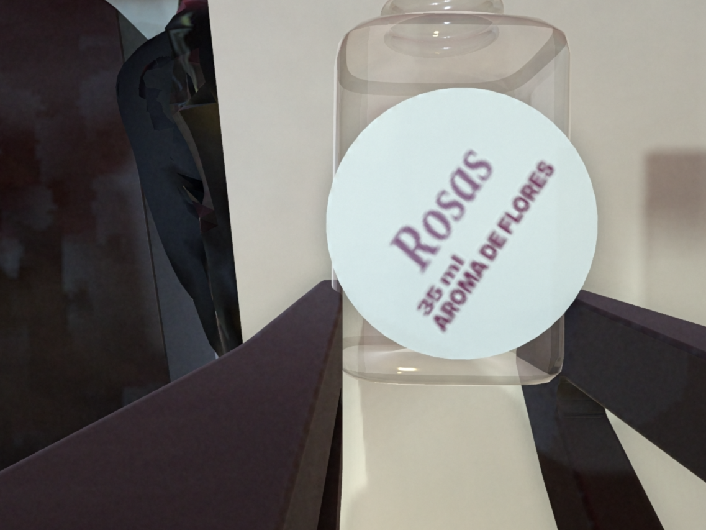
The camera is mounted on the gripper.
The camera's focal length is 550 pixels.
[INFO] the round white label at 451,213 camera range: 6.0 centimetres
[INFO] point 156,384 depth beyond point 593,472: 60.7 centimetres
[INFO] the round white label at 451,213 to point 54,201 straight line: 71.4 centimetres
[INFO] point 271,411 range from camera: 3.0 centimetres
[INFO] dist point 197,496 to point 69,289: 73.0 centimetres
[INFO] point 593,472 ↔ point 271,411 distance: 4.8 centimetres
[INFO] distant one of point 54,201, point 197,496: point 54,201
